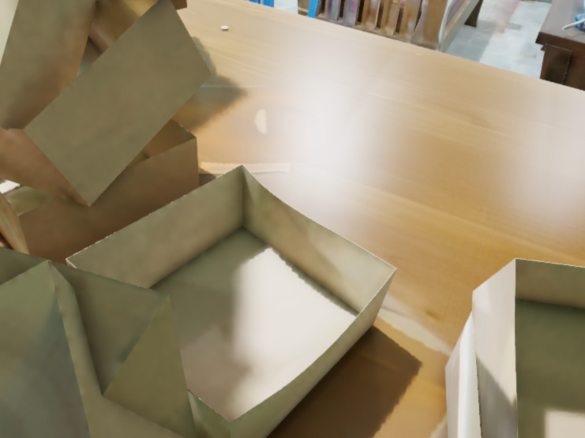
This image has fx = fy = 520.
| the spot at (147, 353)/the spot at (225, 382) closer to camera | The spot at (147, 353). |
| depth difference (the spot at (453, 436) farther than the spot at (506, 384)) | 2.9 inches. |
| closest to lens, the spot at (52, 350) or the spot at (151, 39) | The spot at (52, 350). |
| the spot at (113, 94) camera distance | 14.5 inches. |
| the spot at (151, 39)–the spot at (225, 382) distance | 9.9 inches. |
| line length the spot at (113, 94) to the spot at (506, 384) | 12.2 inches. |
